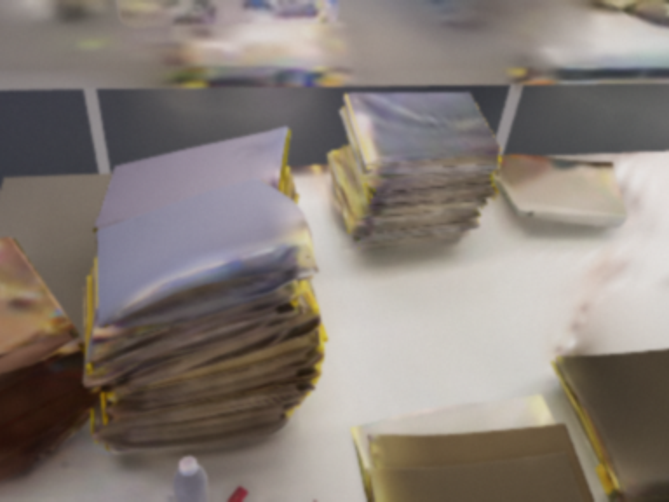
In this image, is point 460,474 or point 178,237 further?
point 460,474

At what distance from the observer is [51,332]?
4.085 feet

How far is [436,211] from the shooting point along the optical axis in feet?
6.256

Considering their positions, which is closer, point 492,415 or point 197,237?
point 197,237

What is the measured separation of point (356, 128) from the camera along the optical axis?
5.965 feet

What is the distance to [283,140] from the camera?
65.60 inches

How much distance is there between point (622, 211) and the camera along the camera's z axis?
6.818 ft

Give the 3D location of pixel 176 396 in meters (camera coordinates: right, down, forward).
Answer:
(-0.300, 0.278, 1.324)

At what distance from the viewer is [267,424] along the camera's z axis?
1.451 meters

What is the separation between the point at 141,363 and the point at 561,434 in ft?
2.912

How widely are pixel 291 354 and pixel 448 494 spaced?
40.7 cm

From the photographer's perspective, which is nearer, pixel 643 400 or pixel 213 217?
pixel 213 217

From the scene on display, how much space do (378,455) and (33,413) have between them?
2.192ft

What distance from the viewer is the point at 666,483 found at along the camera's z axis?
137.5cm

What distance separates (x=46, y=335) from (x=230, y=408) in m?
0.374

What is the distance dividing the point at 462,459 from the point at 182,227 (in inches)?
28.86

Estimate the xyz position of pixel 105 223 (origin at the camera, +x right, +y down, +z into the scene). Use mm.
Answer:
(-473, -56, 1442)

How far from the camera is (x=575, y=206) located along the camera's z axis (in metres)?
2.072

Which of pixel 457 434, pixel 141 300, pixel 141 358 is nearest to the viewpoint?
pixel 141 300

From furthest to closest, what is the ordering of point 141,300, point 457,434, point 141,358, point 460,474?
point 457,434, point 460,474, point 141,358, point 141,300

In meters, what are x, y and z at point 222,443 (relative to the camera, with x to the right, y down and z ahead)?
(-0.233, 0.401, 1.438)

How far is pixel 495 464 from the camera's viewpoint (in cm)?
136.5

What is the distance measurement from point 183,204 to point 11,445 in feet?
1.844
